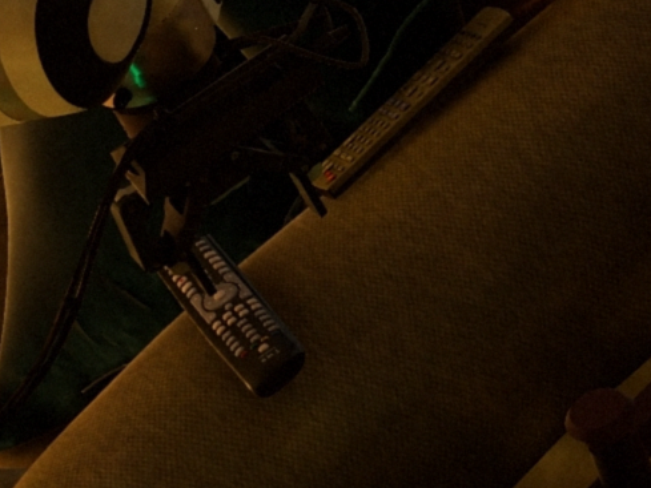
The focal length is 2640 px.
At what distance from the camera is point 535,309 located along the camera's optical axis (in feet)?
6.014

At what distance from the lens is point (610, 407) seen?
49.09 inches

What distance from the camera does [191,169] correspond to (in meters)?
1.607

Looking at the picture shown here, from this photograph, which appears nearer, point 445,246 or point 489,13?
point 445,246

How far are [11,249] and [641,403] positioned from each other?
1077 millimetres

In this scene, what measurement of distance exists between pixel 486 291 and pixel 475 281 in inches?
0.43

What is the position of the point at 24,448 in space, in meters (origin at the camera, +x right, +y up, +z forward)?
(-0.254, -0.173, 2.224)

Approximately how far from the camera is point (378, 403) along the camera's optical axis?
1803 millimetres

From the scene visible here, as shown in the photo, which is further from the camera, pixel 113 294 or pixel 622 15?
pixel 113 294

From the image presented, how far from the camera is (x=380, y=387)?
1.807 metres

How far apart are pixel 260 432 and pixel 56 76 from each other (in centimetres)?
38.1

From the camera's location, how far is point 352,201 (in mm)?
1919

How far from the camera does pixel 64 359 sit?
2.143 m

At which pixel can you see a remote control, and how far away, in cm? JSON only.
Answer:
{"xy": [330, 182], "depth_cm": 193.7}

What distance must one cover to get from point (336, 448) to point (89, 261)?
29.6 cm

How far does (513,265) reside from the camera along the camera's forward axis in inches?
72.41

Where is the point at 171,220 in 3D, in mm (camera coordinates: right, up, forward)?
(-102, 16, 1738)

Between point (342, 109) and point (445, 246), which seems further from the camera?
point (342, 109)
